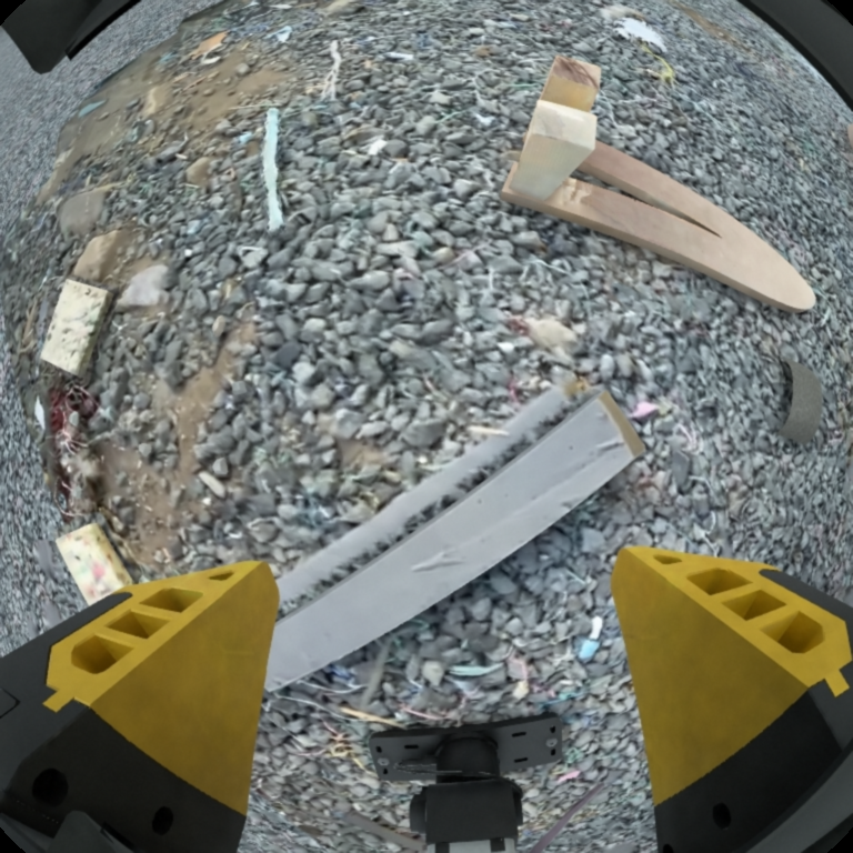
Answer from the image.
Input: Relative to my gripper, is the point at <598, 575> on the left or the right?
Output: Right
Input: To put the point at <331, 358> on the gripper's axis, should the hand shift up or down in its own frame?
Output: Down
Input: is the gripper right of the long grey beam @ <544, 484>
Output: No
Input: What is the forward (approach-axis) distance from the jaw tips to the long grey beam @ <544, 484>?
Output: Roughly 20.1 centimeters
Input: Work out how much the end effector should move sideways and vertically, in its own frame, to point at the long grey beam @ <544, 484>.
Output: Right by 9.1 centimeters; down by 10.7 centimeters
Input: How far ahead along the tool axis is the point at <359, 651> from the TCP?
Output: Roughly 15.6 centimeters
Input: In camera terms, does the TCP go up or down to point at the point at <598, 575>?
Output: Down
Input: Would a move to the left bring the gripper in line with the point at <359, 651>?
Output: Yes
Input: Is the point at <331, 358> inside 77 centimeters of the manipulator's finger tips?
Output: Yes
